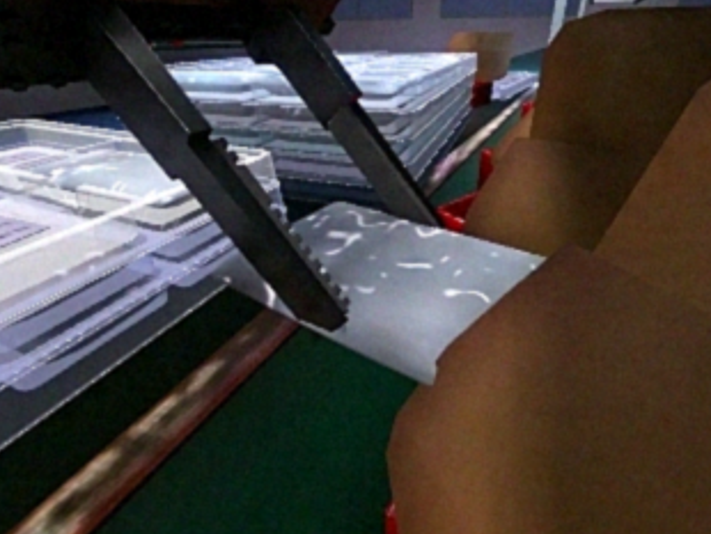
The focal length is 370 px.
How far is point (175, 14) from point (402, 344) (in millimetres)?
124

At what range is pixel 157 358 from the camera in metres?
0.19

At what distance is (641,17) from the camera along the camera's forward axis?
0.09 m

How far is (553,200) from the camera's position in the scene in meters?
0.12

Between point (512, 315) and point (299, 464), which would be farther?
point (299, 464)

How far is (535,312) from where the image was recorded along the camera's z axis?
0.07 m

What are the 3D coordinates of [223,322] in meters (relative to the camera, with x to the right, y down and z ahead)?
(-0.066, 0.028, 0.209)

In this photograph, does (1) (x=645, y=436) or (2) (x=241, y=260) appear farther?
(2) (x=241, y=260)

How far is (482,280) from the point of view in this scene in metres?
0.10

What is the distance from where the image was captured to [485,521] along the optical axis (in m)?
0.06

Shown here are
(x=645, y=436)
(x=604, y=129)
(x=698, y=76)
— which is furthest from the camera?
(x=604, y=129)

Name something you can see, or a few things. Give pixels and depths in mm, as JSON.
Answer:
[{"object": "clear plastic tray", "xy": [122, 287], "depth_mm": 184}]

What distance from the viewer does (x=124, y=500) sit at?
5.34 inches

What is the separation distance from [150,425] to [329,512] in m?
0.08

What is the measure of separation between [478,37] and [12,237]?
86.5cm

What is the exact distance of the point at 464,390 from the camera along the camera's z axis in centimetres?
7.3

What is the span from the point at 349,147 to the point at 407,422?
0.306ft

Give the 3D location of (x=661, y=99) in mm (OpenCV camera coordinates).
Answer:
(95, -52, 101)
